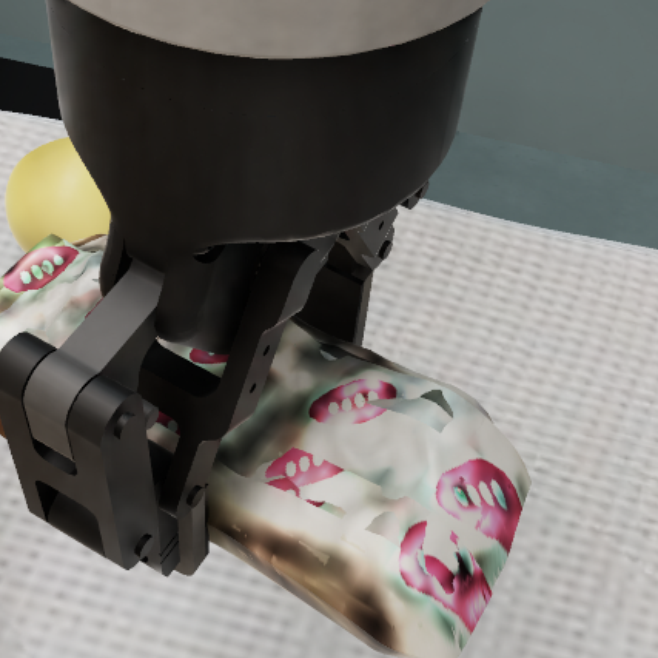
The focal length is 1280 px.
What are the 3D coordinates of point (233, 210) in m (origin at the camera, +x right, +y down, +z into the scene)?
(-0.016, -0.020, 0.212)

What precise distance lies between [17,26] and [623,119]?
0.92 meters

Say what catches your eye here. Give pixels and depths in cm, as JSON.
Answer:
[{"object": "snack pack", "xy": [345, 530], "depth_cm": 28.9}]

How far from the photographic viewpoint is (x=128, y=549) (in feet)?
0.84

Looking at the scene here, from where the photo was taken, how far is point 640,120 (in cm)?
186.9

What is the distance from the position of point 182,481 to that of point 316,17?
0.410ft

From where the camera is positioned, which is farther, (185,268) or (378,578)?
(378,578)

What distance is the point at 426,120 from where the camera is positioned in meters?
0.21

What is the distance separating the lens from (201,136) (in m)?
0.20

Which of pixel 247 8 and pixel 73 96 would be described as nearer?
pixel 247 8

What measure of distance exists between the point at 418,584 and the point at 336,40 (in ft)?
0.47

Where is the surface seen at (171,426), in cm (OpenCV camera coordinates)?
(-3.8, 2.3, 30.9)

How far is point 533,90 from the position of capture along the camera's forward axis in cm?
190.2

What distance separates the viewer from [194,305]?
0.23 m

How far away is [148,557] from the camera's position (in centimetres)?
29.8

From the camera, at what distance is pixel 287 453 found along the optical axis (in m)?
0.30

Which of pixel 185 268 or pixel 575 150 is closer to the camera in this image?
pixel 185 268

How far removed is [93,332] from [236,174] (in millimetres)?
43
